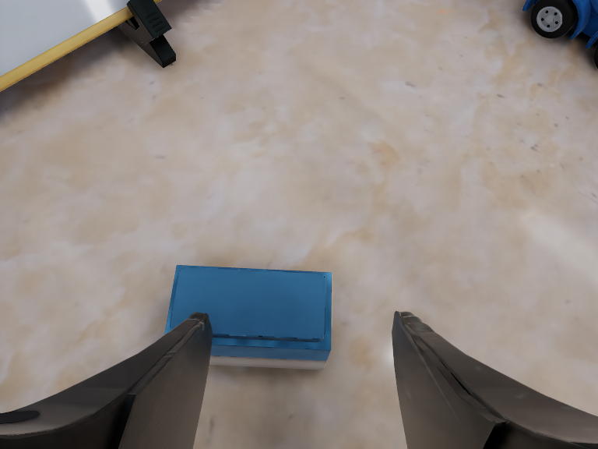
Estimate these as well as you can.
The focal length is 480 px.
### To center the gripper on the black holder @ column 143, row 11, go left or right?
Left.

### How much space is there between your fingertips and the surface at column 120, row 51? A rough figure will do.
About 10 inches.

### Distance of the surface at column 529, row 203 from the gripper fingertips? A rough figure will do.
About 7 inches.

### Work out how far left or right the surface at column 104, row 143 is from the claw. A rough figure will do.
Left 4 inches.

### How far ahead of your fingertips is the black holder @ column 143, row 11, counting only the way the gripper faces? A rough figure will do.
About 8 inches.

### would 2.5 inches of forward travel leave the gripper short of the surface at column 104, row 143
Yep.

